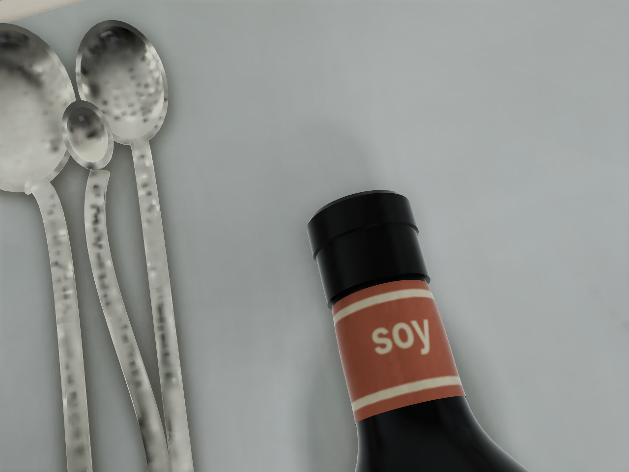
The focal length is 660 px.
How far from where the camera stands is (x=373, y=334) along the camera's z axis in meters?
0.17

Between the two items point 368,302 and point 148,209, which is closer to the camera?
point 368,302

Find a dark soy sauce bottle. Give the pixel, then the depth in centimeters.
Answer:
[367, 300], 17.4 centimeters

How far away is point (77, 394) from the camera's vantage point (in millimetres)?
194

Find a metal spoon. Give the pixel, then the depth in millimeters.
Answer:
(138,94), 241 millimeters

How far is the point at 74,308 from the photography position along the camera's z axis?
20.2 centimetres

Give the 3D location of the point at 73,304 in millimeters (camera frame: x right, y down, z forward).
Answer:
(-74, 21, 203)

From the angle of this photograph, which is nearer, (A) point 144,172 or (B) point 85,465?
(B) point 85,465

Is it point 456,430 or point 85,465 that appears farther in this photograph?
point 85,465

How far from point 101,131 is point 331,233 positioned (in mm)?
96

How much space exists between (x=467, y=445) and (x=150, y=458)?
9.2 centimetres

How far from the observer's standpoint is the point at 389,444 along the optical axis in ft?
0.53

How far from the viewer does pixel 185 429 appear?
0.20m

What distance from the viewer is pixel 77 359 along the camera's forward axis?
19.7 cm

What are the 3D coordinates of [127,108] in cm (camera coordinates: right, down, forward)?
(-6.8, -4.6, 23.9)

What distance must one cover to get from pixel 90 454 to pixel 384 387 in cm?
8.9

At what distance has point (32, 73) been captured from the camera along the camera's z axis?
0.23m

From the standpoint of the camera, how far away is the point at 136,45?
0.788 feet
